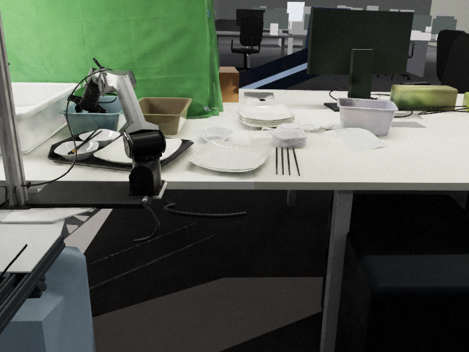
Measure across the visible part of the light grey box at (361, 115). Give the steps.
Actual span ≈ 21.4 cm
Edge pixels: (340, 114), (393, 118)
Apparent span = √((393 - 340)² + (118 - 114)²) = 53 px
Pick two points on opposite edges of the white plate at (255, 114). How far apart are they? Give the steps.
Actual span ≈ 23.8 cm
Edge pixels: (239, 113), (291, 112)
Apparent span = √((291 - 239)² + (113 - 112)²) = 52 px
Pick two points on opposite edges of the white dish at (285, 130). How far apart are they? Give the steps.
Actual span ≈ 12.0 cm
Edge pixels: (272, 131), (304, 131)
Apparent span = 304 - 272 = 32 px
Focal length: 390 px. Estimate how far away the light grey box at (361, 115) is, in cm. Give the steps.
Distance = focal length × actual span / apparent span = 390 × 21.4 / 53 = 157.5 cm
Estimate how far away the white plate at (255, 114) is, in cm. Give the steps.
Distance = focal length × actual span / apparent span = 390 × 23.8 / 52 = 178.5 cm
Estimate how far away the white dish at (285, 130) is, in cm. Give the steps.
Distance = focal length × actual span / apparent span = 390 × 12.0 / 32 = 146.2 cm
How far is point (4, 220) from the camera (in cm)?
91.4
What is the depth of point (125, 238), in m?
2.168
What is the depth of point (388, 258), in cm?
115.3
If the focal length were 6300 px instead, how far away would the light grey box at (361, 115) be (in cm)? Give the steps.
Distance = focal length × actual span / apparent span = 6300 × 21.4 / 53 = 2543.8 cm
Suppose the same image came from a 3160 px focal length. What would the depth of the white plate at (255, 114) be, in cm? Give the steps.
Distance = focal length × actual span / apparent span = 3160 × 23.8 / 52 = 1446.3 cm
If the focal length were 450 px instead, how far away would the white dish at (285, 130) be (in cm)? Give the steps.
Distance = focal length × actual span / apparent span = 450 × 12.0 / 32 = 168.8 cm
